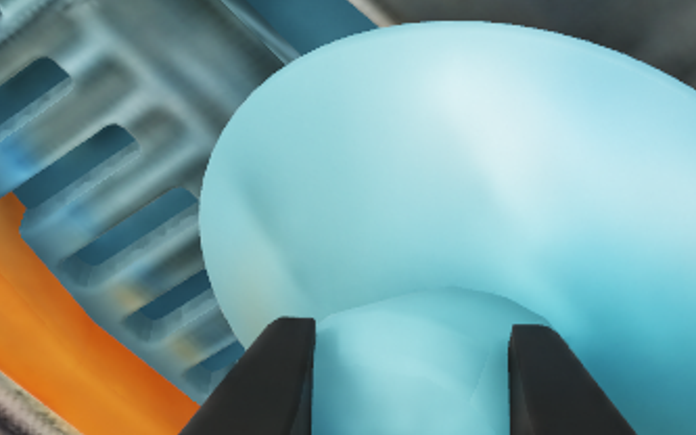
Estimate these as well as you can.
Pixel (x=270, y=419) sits 3.7 inches from the camera.
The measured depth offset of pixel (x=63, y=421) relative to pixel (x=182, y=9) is 1.0 inches.
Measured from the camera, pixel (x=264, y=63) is 5.4 inches away.
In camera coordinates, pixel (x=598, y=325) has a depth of 4.8 inches.
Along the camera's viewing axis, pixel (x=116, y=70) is 5.5 inches out.
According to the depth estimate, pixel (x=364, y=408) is 4.3 inches from the camera.
